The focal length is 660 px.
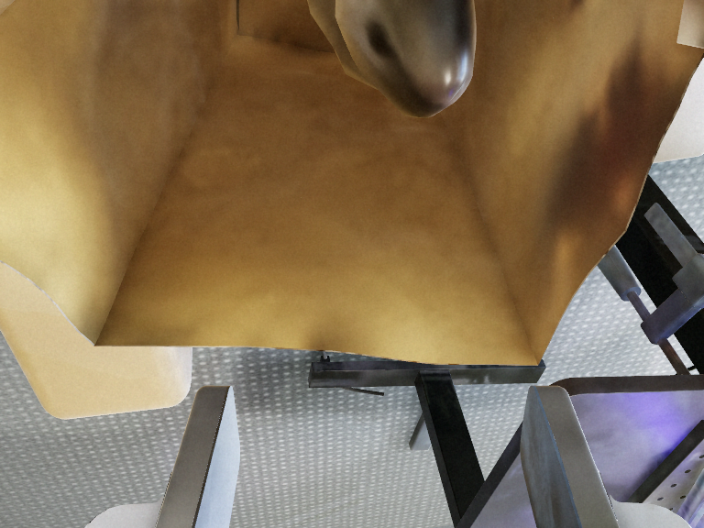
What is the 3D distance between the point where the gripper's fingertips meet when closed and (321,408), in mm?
1673

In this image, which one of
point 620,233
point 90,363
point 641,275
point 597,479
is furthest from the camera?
point 641,275

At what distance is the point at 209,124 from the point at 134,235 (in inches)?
4.49

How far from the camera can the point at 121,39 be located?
0.298m

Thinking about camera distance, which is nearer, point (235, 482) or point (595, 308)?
point (235, 482)

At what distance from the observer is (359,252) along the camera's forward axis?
0.953ft

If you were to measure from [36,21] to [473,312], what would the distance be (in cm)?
19.8

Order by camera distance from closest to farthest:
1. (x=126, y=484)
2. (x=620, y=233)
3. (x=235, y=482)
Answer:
1. (x=235, y=482)
2. (x=620, y=233)
3. (x=126, y=484)

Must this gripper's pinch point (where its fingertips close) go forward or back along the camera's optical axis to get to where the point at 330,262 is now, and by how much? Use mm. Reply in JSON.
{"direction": "forward", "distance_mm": 138}

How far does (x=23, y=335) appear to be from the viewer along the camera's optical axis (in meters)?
0.417

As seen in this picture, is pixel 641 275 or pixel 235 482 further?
pixel 641 275

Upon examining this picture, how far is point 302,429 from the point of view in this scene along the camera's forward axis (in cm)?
183.0

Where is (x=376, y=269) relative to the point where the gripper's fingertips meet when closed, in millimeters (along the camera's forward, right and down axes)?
(140, 5, -28)

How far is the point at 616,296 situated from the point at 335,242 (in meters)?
1.473

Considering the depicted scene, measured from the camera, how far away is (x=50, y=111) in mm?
233

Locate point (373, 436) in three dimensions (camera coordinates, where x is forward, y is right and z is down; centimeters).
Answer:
(191.9, 6.3, 50.6)

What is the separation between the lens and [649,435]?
0.559 m

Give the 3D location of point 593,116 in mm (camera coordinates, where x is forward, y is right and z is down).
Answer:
(249, 92, -56)

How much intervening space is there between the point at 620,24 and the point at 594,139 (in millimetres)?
44

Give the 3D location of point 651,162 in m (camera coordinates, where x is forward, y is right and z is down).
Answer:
(0.208, 0.095, -0.032)

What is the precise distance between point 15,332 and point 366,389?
138.4 cm

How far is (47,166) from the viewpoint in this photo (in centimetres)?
22.5

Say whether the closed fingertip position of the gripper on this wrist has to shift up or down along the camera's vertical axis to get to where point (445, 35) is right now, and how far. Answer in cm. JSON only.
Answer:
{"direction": "up", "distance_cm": 11.6}

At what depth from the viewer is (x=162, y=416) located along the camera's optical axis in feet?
5.519

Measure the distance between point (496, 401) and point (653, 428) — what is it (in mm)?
1378

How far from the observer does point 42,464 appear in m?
1.743

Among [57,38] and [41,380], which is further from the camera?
[41,380]
